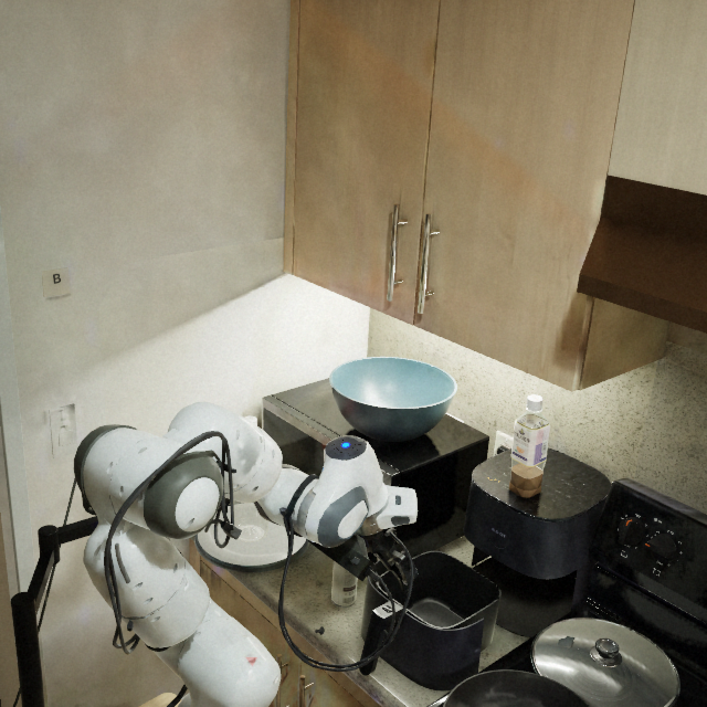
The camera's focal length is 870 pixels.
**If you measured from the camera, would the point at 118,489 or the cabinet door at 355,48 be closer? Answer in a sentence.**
Of the point at 118,489 and the cabinet door at 355,48, the one in front from the camera's view is the point at 118,489.

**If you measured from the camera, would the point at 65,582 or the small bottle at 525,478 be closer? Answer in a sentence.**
Of the point at 65,582 and the small bottle at 525,478, the one in front from the camera's view is the small bottle at 525,478.

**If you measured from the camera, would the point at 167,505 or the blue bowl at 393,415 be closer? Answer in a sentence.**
Of the point at 167,505 and the blue bowl at 393,415, the one in front from the camera's view is the point at 167,505.

